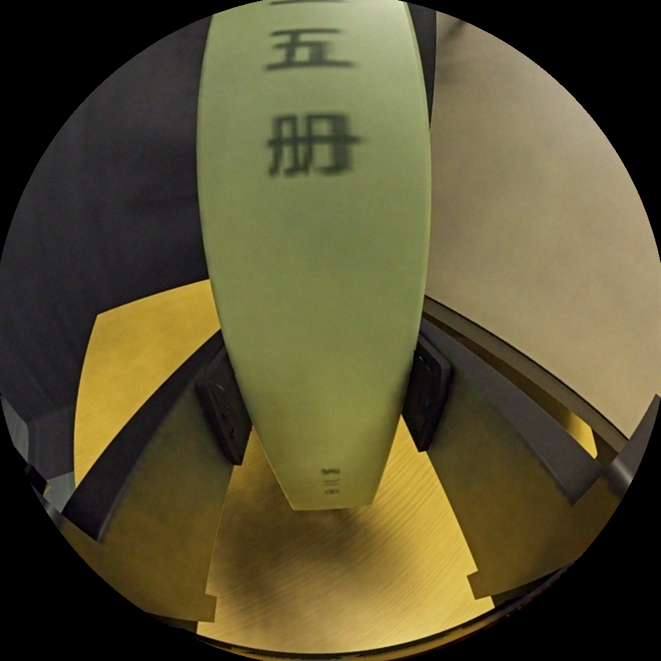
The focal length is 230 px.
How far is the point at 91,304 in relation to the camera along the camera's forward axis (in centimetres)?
67.6

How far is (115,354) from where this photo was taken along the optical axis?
10.80 inches

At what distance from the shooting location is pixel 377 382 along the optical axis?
2.01 inches

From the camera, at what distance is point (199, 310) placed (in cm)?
40.9

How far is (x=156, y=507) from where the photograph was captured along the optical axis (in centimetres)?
1.7

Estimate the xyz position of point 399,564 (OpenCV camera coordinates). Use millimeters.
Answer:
(59, 199, 119)

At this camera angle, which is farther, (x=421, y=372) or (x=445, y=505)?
(x=445, y=505)

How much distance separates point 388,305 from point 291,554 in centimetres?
21.1

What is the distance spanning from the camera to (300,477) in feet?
0.23

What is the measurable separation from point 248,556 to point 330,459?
0.17m

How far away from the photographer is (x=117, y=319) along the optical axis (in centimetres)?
34.9

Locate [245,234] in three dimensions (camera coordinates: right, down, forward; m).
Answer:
(-0.014, -0.016, 0.034)

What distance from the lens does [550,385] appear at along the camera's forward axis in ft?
0.45

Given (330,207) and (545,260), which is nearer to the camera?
(330,207)

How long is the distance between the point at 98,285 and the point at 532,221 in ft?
4.40

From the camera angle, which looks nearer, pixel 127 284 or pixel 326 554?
pixel 326 554

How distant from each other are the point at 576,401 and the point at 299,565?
27.5 centimetres
